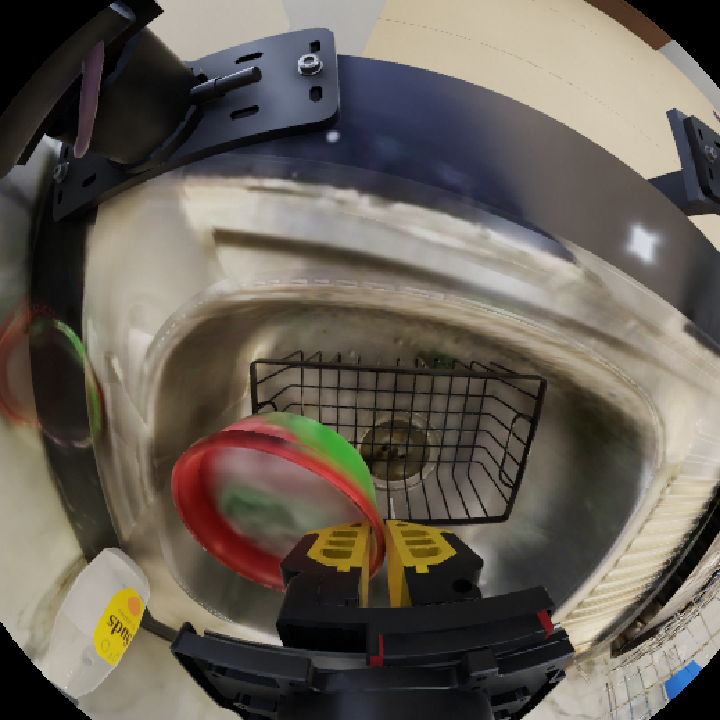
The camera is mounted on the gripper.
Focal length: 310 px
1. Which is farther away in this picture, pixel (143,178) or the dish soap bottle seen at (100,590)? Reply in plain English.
That would be the dish soap bottle seen at (100,590).
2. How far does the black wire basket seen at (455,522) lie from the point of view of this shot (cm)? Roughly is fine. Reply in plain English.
Approximately 28 cm.
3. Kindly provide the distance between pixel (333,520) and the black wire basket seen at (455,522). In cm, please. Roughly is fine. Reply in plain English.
It comes to 20 cm.
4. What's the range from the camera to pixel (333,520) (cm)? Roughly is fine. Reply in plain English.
Around 15 cm.
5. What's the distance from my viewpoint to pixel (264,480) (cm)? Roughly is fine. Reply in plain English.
The camera is 14 cm from pixel (264,480).
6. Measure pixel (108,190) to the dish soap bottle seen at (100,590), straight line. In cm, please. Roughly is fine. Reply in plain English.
Roughly 30 cm.
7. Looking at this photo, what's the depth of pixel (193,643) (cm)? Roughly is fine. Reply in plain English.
Looks like 4 cm.
